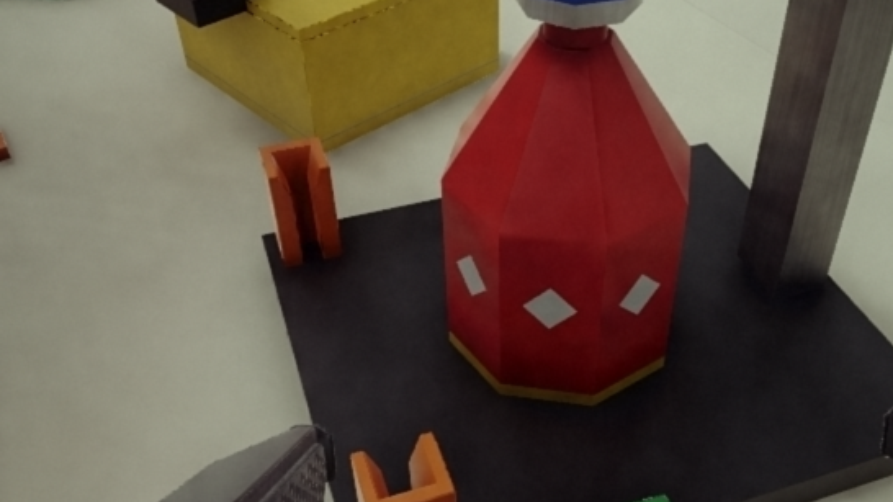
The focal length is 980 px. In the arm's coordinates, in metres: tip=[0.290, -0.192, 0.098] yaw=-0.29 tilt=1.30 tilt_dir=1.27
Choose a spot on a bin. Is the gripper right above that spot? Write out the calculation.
Bin: at (278, 30)
Where the gripper would land: below the picture
Error right in the picture ~ -0.080 m
Error up in the picture ~ 0.216 m
Picture right, in the arm's axes = (cos(yaw), sin(yaw)) = (cos(-0.29), sin(-0.29)) = (0.958, -0.286)
Picture up, in the arm's axes = (-sin(yaw), cos(yaw)) = (0.286, 0.958)
Move = error right * picture right + error up * picture up = -0.080 * (0.958, -0.286) + 0.216 * (0.286, 0.958) = (-0.015, 0.230) m
Goal = tip + move = (0.290, -0.192) + (-0.015, 0.230) = (0.275, 0.038) m
Distance to move = sqrt((-0.015)**2 + 0.230**2) = 0.230 m
Lined up (within 0.02 m)? 0.230 >= 0.02, so no
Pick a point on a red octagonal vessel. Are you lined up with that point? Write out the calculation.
Red octagonal vessel: at (555, 131)
Where the gripper would land: below the picture
Error right in the picture ~ 0.000 m
Error up in the picture ~ 0.100 m
Picture right, in the arm's axes = (cos(yaw), sin(yaw)) = (cos(-0.29), sin(-0.29)) = (0.958, -0.286)
Picture up, in the arm's axes = (-sin(yaw), cos(yaw)) = (0.286, 0.958)
Move = error right * picture right + error up * picture up = 0.000 * (0.958, -0.286) + 0.100 * (0.286, 0.958) = (0.029, 0.096) m
Goal = tip + move = (0.290, -0.192) + (0.029, 0.096) = (0.319, -0.096) m
Distance to move = sqrt(0.029**2 + 0.096**2) = 0.100 m
Lined up (within 0.02 m)? 0.100 >= 0.02, so no
